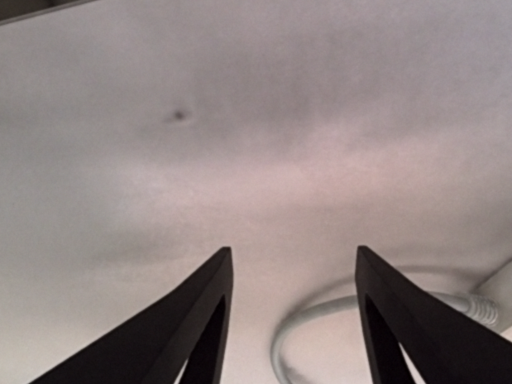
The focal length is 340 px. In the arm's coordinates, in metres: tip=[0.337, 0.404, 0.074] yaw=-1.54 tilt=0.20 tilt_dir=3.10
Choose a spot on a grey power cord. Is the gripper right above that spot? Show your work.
Grey power cord: at (349, 303)
Spot straight below the gripper: (294, 174)
Error right in the image ≈ 0.031 m
Error up in the image ≈ -0.077 m
Image right, in the arm's axes = (cos(yaw), sin(yaw)) = (cos(-1.54), sin(-1.54)) = (0.031, -1.000)
Image up, in the arm's axes = (-sin(yaw), cos(yaw)) = (1.000, 0.031)
Move = error right · image right + error up · image up = 0.031 · (0.031, -1.000) + (-0.077) · (1.000, 0.031) = (-0.076, -0.033) m
Target = tip + move = (0.337, 0.404) + (-0.076, -0.033) = (0.261, 0.371) m
Distance to move = √((-0.076)² + (-0.033)²) = 0.083 m
Lined up (within 0.02 m)? 0.083 ≥ 0.02, so no
